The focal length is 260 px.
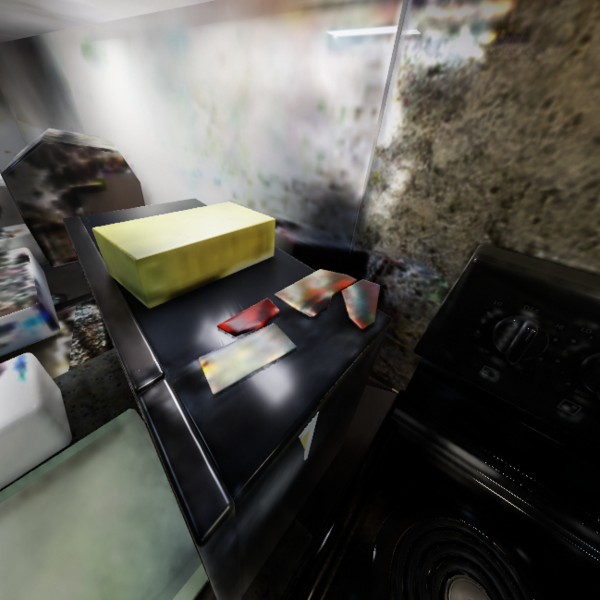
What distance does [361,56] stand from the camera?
33.0 cm

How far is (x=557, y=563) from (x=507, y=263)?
355 mm

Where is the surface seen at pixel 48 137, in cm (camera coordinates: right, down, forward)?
(-65.8, -43.0, 66.7)

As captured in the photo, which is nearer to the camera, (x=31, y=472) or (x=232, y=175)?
(x=31, y=472)

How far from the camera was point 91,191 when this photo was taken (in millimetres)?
733

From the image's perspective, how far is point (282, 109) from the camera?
43.0 cm

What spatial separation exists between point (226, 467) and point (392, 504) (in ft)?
0.991

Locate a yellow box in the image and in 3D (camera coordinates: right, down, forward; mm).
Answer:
[172,245], at (-121, -53, 245)

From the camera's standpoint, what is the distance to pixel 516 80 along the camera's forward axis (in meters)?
0.265

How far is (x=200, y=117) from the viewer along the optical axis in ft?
1.827

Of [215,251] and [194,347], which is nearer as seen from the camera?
[194,347]

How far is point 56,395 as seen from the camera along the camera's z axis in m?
0.449

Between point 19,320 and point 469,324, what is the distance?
0.758m

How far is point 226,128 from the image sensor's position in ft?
1.719

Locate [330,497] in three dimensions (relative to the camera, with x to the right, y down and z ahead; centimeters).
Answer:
(4.4, 28.6, 39.2)

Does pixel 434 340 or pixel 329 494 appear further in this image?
pixel 329 494

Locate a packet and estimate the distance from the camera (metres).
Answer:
(235, 364), 0.205 metres

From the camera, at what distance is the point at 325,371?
0.213m

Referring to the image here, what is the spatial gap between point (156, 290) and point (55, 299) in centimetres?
106.3
